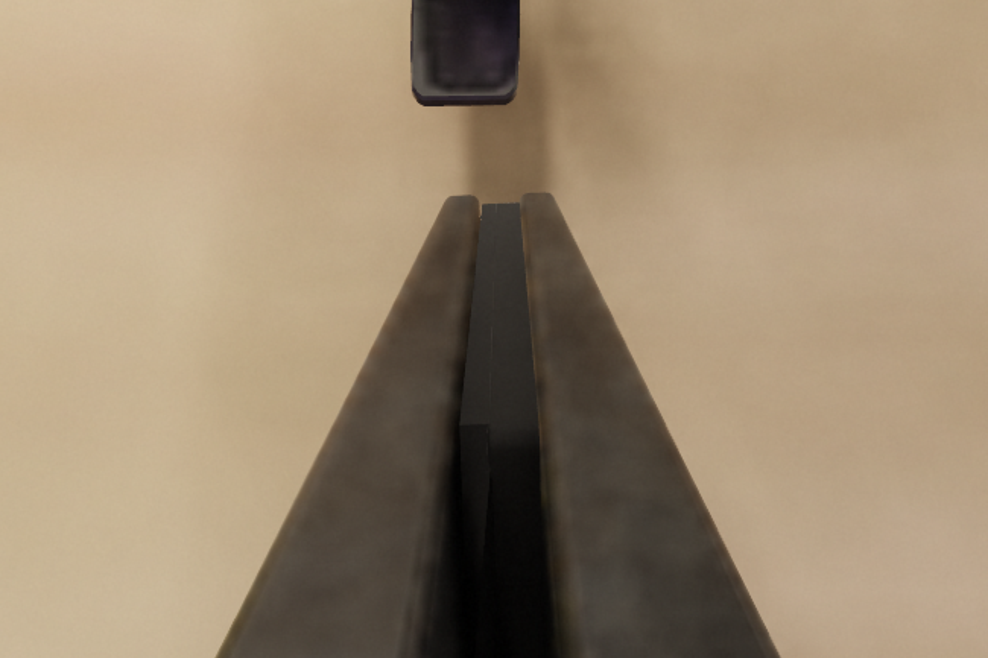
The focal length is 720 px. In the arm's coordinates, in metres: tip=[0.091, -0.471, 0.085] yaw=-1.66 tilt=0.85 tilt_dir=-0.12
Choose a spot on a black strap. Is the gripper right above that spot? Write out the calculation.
Black strap: pixel (447, 38)
Spot straight below the gripper: (501, 427)
Error right in the picture ≈ -0.009 m
Error up in the picture ≈ 0.054 m
Picture right, in the arm's axes = (cos(yaw), sin(yaw)) = (cos(-1.66), sin(-1.66)) = (-0.089, -0.996)
Picture up, in the arm's axes = (-sin(yaw), cos(yaw)) = (0.996, -0.089)
Move = error right * picture right + error up * picture up = -0.009 * (-0.089, -0.996) + 0.054 * (0.996, -0.089) = (0.055, 0.004) m
New position = tip + move = (0.091, -0.471) + (0.055, 0.004) = (0.146, -0.467) m
Distance to move = sqrt(0.055^2 + 0.004^2) = 0.055 m
Lined up (within 0.02 m)? 0.055 >= 0.02, so no
